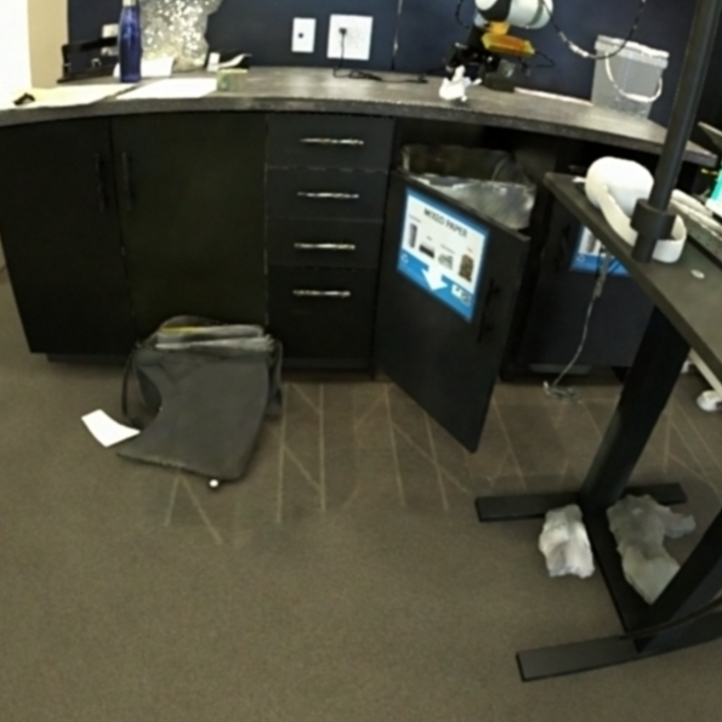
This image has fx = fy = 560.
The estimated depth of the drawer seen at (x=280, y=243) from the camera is 4.8 ft.
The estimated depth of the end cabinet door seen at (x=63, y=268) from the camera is 4.8 ft.
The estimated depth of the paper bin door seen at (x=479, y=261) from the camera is 3.9 ft.
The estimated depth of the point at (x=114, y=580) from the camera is 3.7 ft.
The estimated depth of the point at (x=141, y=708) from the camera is 2.9 ft.
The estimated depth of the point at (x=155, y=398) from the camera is 5.1 ft.
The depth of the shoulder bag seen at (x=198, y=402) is 4.8 ft.
